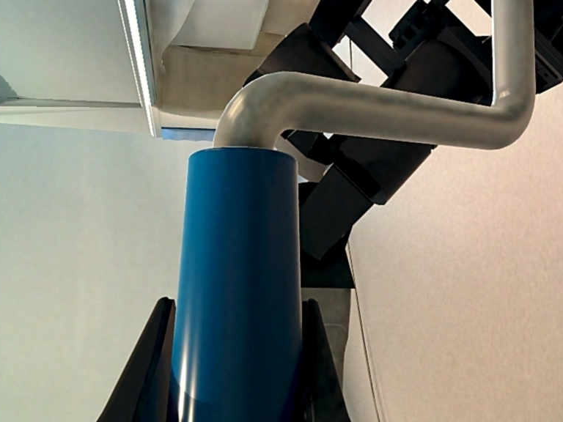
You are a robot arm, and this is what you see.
1. is the surface at [424, 397] nearer to camera compared to the surface at [484, 145]
No.
2. depth of the bed crank at [241, 189]
Answer in millimeters. Leave out the unit.
111
3. Give me the depth of the surface at [490, 395]. Answer in millimeters. Leave out the unit.
1085
4. When you look at this picture and think about how far things are from the camera, which would you say is nearer, the surface at [278, 313] or the surface at [418, 201]?
surface at [278, 313]
